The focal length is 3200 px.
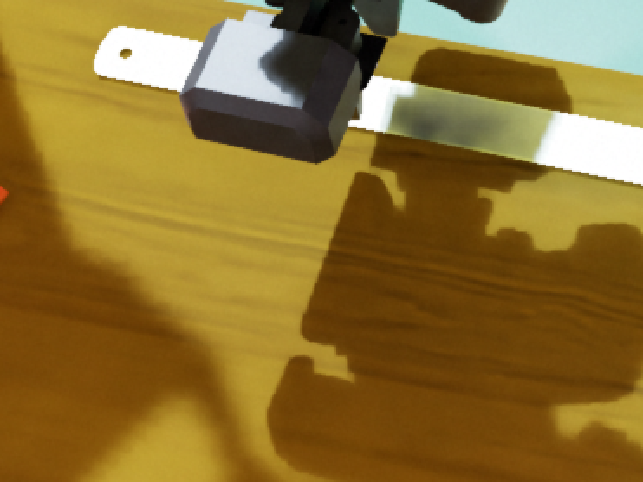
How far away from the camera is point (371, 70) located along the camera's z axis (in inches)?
48.84

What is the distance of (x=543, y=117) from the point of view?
1.323m

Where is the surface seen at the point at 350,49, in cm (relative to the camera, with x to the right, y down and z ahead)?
(1.1, -7.3, 122.7)

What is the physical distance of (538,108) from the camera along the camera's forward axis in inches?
52.21

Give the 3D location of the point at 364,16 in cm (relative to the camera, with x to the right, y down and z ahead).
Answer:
(1.8, -9.3, 132.9)

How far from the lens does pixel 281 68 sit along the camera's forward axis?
1208 mm

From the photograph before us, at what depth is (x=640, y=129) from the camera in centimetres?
131.1

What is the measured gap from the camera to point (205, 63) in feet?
3.991

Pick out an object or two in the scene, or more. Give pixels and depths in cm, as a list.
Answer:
- ruler (408, 115): 133.6 cm

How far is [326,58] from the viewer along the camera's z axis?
120.9cm

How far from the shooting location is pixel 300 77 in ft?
3.952
